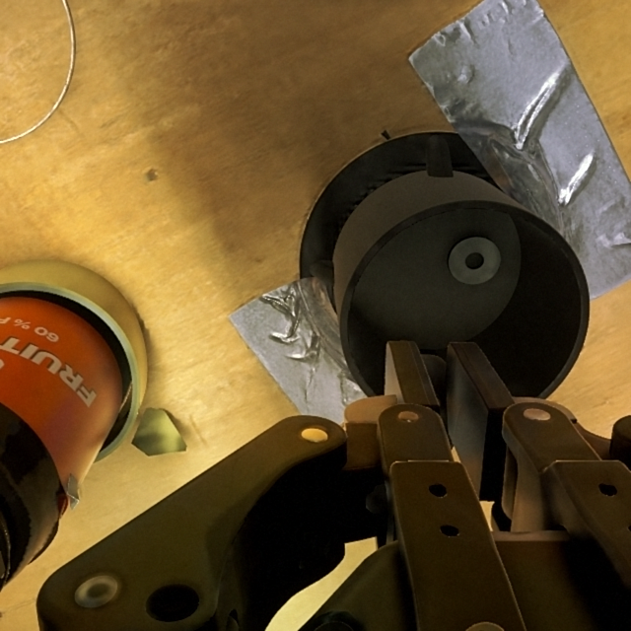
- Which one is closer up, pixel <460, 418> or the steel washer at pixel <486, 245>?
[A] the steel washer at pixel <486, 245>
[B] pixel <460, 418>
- B
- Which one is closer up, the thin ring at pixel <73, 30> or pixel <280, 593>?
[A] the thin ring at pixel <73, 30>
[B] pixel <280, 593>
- B
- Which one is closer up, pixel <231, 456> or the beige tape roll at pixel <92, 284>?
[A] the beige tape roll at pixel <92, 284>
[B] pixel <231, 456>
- B
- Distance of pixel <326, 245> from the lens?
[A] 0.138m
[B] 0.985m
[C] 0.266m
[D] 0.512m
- C
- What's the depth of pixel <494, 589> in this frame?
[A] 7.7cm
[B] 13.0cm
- A
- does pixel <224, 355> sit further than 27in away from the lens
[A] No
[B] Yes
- A
